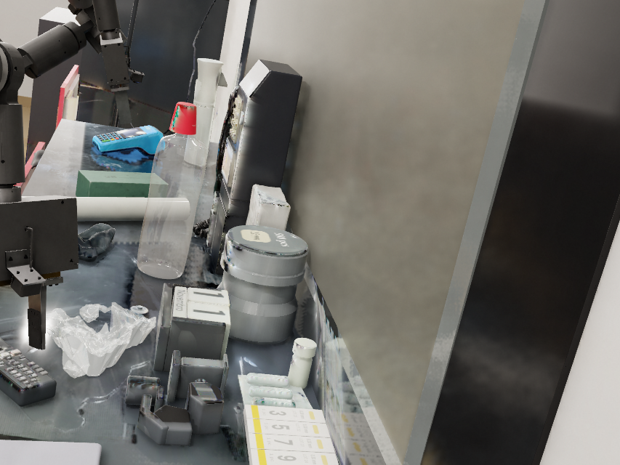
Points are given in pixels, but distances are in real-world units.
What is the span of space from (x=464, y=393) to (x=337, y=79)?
1.992 feet

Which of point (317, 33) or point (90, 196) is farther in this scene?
point (90, 196)

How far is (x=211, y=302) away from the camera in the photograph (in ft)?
3.53

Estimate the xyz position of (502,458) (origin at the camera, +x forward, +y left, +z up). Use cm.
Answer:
(55.0, -12.9, -15.2)

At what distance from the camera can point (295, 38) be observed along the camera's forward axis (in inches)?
57.97

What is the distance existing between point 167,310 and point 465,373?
20.20 inches

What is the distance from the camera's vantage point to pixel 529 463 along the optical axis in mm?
515

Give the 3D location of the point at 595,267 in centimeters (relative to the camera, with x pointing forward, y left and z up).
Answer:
(47.3, -16.5, -2.0)

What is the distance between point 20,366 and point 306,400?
1.107 feet

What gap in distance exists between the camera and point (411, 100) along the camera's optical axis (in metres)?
0.81

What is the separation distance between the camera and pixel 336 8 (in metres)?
1.18

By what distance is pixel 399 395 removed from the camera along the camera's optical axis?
2.434ft

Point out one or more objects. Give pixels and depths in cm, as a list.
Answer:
- dark grey holder (196, 415): 89.2 cm
- crumpled clear plastic wrap (105, 351): 96.8 cm
- round jar (274, 311): 113.1 cm
- black remote control (22, 386): 87.9 cm
- clear bottle (181, 155): 121.7 cm
- small white capped bottle (307, 348): 102.3 cm

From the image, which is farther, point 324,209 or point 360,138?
point 324,209

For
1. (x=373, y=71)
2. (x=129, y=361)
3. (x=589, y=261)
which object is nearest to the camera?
(x=589, y=261)

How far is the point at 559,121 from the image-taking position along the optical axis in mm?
535

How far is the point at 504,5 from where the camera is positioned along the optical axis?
0.63 metres

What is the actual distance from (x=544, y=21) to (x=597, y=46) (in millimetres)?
79
